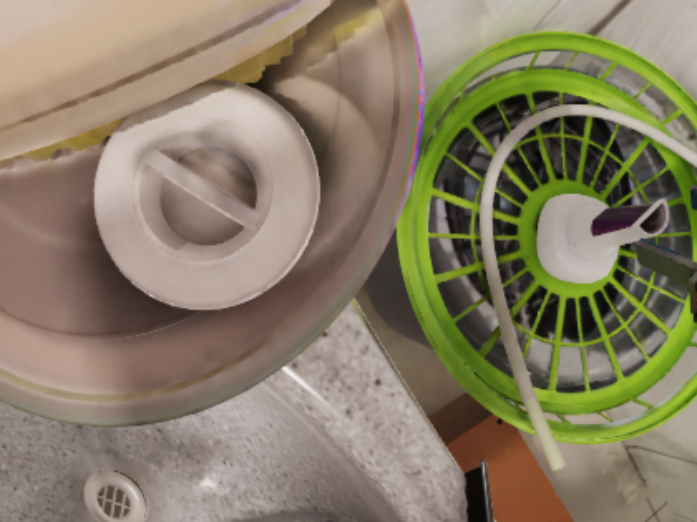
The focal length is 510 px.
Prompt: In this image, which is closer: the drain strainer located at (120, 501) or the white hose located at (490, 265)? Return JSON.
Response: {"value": "drain strainer"}

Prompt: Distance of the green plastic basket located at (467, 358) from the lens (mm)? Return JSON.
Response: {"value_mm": 507}

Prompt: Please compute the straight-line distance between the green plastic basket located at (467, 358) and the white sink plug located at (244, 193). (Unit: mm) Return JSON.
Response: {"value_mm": 461}

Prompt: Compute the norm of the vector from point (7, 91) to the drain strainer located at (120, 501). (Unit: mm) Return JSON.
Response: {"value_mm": 438}

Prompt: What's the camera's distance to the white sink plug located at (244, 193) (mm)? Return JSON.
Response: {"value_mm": 80}

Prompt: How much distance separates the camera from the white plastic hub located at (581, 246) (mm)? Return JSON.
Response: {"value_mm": 502}

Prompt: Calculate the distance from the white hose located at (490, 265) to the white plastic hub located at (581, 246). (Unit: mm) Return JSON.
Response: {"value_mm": 102}

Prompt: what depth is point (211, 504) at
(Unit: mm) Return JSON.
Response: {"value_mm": 390}

